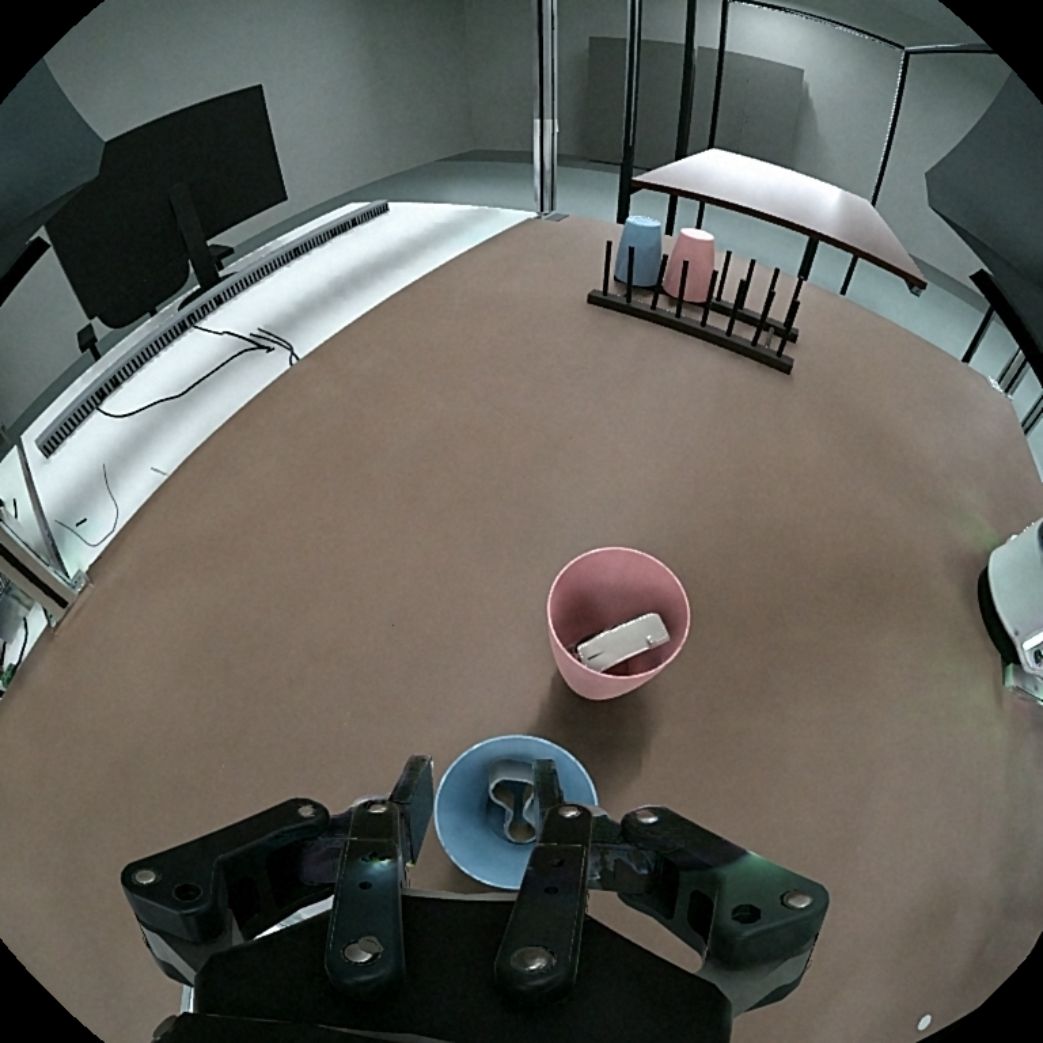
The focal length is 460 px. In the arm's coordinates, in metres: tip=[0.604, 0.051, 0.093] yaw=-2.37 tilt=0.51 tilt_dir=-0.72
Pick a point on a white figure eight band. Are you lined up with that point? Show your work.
White figure eight band: at (524, 770)
Going straight down, the gripper lands at: (506, 796)
Offset right in the picture ≈ 0.012 m
Offset up in the picture ≈ 0.015 m
Picture right, in the arm's axes = (cos(yaw), sin(yaw)) = (cos(-2.37), sin(-2.37)) = (-0.717, -0.697)
Picture up, in the arm's axes = (-sin(yaw), cos(yaw)) = (0.697, -0.717)
Move = offset right · picture right + offset up · picture up = 0.012 · (-0.717, -0.697) + 0.015 · (0.697, -0.717) = (0.002, -0.019) m
New position = tip + move = (0.604, 0.051) + (0.002, -0.019) = (0.606, 0.032) m
Distance to move = √(0.002² + (-0.019)²) = 0.019 m
Lined up (within 0.02 m)? 0.019 < 0.02, so yes
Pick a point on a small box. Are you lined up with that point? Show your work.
Small box: at (629, 632)
Going straight down, the gripper lands at: (506, 796)
Offset right in the picture ≈ 0.076 m
Offset up in the picture ≈ 0.088 m
Picture right, in the arm's axes = (cos(yaw), sin(yaw)) = (cos(-2.37), sin(-2.37)) = (-0.717, -0.697)
Picture up, in the arm's axes = (-sin(yaw), cos(yaw)) = (0.697, -0.717)
Move = offset right · picture right + offset up · picture up = 0.076 · (-0.717, -0.697) + 0.088 · (0.697, -0.717) = (0.007, -0.116) m
New position = tip + move = (0.604, 0.051) + (0.007, -0.116) = (0.611, -0.065) m
Distance to move = √(0.007² + (-0.116)²) = 0.116 m
Lined up (within 0.02 m)? 0.116 ≥ 0.02, so no
